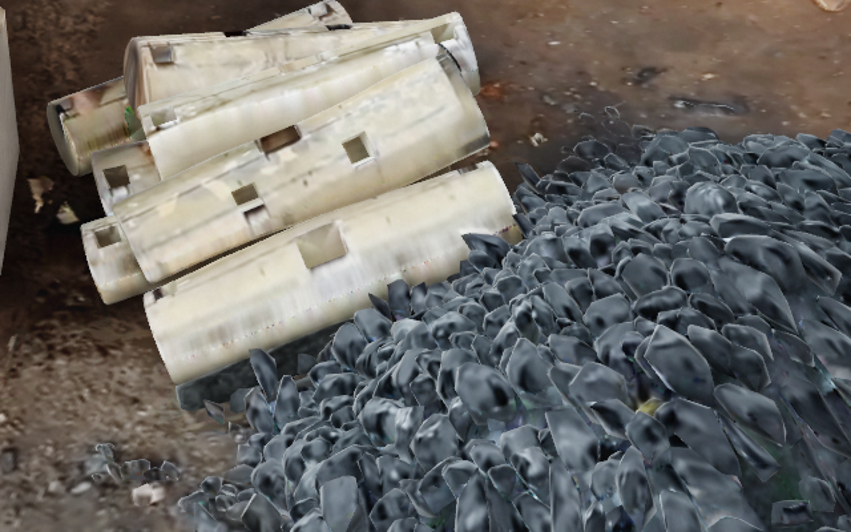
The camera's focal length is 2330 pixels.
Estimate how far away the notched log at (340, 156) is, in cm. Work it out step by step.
True span ≈ 25.9 cm
Opposite edges: (133, 252), (473, 96)
Apparent span = √((473 − 133)² + (252 − 96)²) = 374 px
Depth = focal length × true span / apparent span = 2330 × 25.9 / 374 = 161.4 cm
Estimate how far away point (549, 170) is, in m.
1.780
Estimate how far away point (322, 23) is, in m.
1.837
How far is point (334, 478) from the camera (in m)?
1.460
